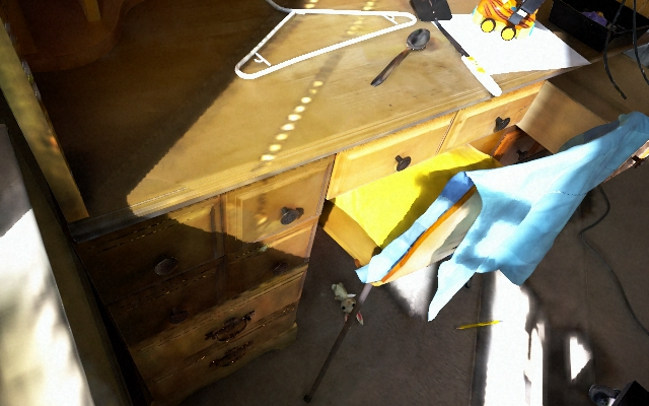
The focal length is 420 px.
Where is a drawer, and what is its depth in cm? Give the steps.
Pixel: (240, 316)
Opposite edges: (135, 364), (304, 283)
Apparent size = sqrt((304 - 135)^2 + (364 - 283)^2) = 187 px
Actual size ≈ 34.8 cm
Depth = focal length * actual size / apparent size = 420 * 34.8 / 187 = 78.2 cm
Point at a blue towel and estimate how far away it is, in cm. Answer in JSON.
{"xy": [614, 145], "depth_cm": 61.6}
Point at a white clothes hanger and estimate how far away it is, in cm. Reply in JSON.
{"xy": [238, 72], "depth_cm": 64.9}
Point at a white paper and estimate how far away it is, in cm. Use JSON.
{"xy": [524, 58], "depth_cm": 82.9}
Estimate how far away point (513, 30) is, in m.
0.847
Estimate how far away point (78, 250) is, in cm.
47.9
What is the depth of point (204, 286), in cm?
68.8
